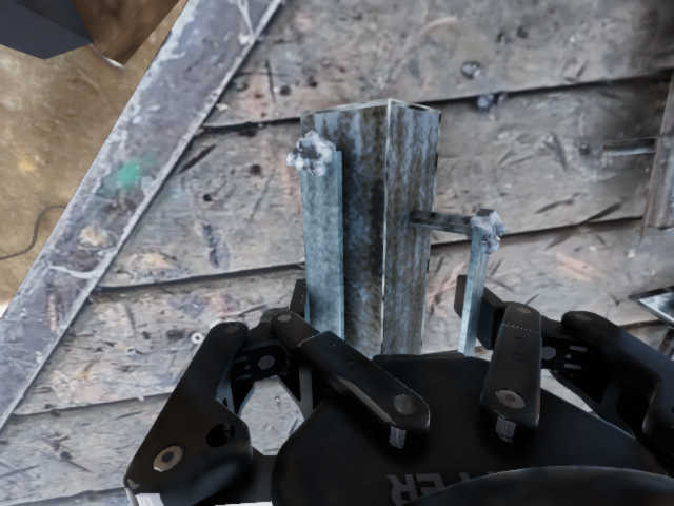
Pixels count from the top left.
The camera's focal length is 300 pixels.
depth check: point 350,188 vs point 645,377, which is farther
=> point 350,188
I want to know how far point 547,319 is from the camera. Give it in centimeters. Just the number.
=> 11.7
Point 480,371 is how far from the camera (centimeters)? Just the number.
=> 8.7
